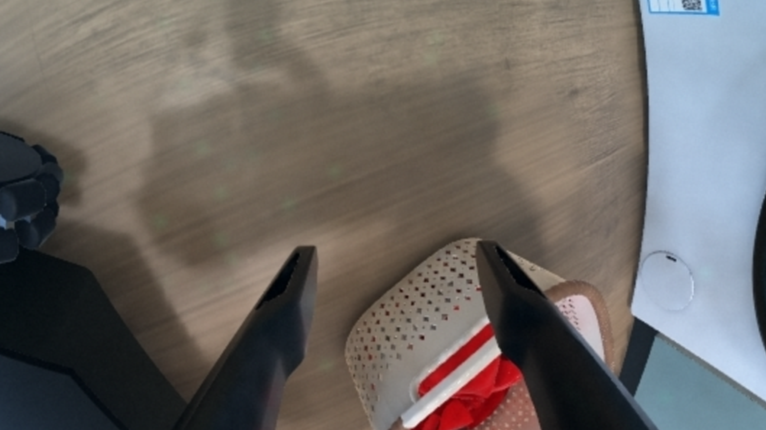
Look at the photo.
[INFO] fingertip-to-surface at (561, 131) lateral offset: right by 0.20m
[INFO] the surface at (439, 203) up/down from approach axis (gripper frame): down by 0.11m
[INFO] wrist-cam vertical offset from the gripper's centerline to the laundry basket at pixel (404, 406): down by 0.18m
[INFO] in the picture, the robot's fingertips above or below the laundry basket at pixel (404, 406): above
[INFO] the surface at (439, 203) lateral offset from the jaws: right by 0.05m
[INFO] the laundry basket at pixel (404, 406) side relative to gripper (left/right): right
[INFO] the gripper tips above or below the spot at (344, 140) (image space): below
